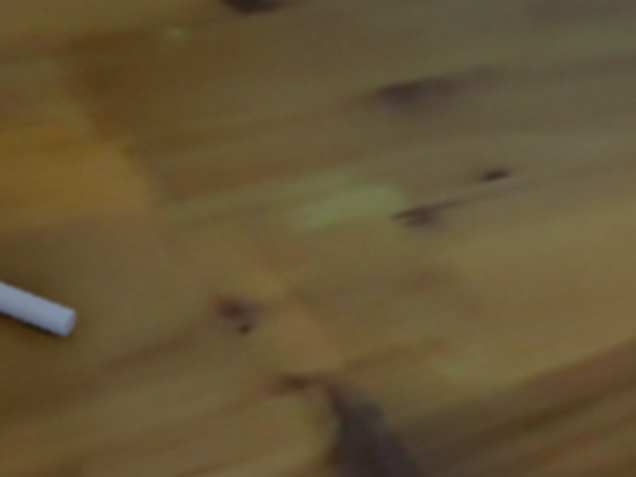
Is it the case that the point at column 344, row 181 lies farther from the camera than the point at column 115, row 376? Format: JSON

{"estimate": true}

camera to the point at column 395, row 15 distance pls
Use m. Roughly is fine. Format: JSON

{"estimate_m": 0.42}

Estimate the camera's range to the point at column 166, row 302. Use m. Roughly is fine. Format: JSON

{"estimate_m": 0.28}

depth of the point at column 509, row 367
Use m. Roughly is fine. Format: JSON

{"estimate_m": 0.29}

camera to the point at column 87, row 253 distance pls
Use m. Roughly is fine. Format: JSON

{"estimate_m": 0.29}

